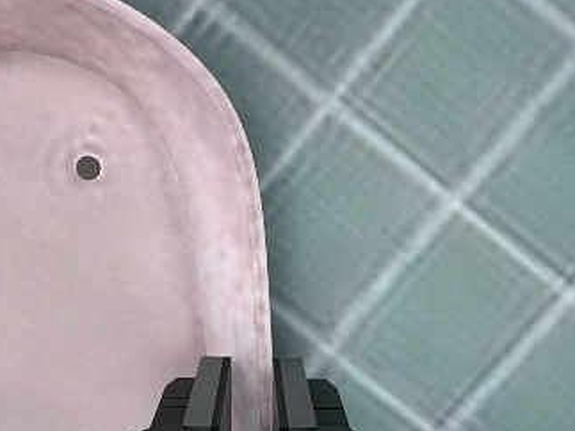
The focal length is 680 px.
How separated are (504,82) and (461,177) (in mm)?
24

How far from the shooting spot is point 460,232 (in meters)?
0.168

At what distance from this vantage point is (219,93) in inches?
5.33

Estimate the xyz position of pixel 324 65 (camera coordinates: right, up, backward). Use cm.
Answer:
(0.9, 3.5, -16.0)

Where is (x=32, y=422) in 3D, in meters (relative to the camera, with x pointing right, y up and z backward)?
(-0.064, -0.052, -0.167)

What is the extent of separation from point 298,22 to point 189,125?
3.7cm

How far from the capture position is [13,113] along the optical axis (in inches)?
6.06

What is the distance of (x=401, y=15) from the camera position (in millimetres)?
159

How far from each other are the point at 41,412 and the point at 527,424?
12.3 cm

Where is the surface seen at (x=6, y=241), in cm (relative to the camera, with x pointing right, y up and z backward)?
(-6.8, -0.6, -15.9)

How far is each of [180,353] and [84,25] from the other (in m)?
0.080

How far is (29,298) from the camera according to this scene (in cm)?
16.1

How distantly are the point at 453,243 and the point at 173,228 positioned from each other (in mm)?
68

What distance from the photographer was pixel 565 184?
0.167 metres

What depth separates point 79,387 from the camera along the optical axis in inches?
6.52

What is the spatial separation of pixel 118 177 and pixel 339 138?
0.175 feet

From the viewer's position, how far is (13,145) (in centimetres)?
15.5

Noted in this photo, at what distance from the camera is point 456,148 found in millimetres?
164
